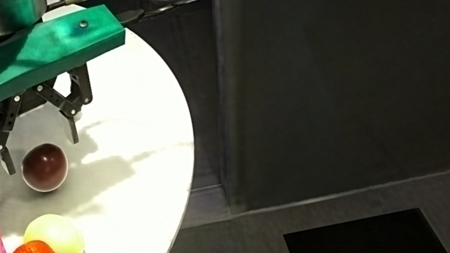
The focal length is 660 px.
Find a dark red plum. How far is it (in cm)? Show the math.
Pixel: (40, 164)
Edges: (40, 144), (49, 191)
Span in the image = sqrt((49 - 40)^2 + (191 - 144)^2) = 48 px
Actual span ≈ 5.2 cm
Depth = focal length * actual span / span in the image = 660 * 5.2 / 48 = 71.5 cm
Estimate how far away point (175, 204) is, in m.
0.700
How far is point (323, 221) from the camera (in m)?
2.060
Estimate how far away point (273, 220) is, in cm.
208.9
